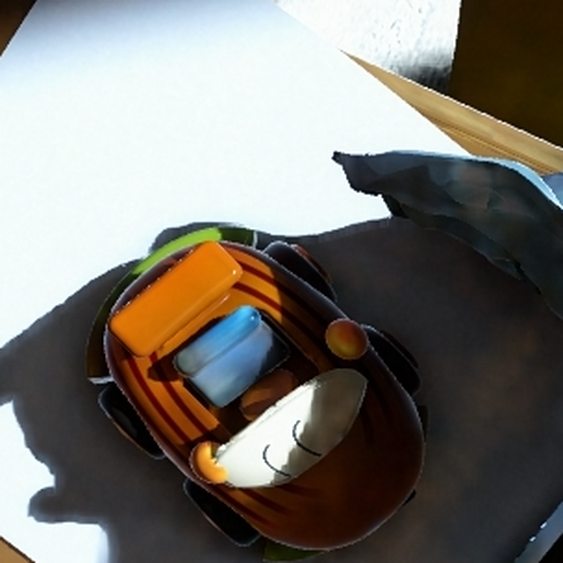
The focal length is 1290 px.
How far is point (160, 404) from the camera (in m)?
0.43
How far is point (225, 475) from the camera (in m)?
0.41
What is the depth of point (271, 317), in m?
0.43
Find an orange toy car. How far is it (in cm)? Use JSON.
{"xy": [271, 386], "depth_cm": 42.4}
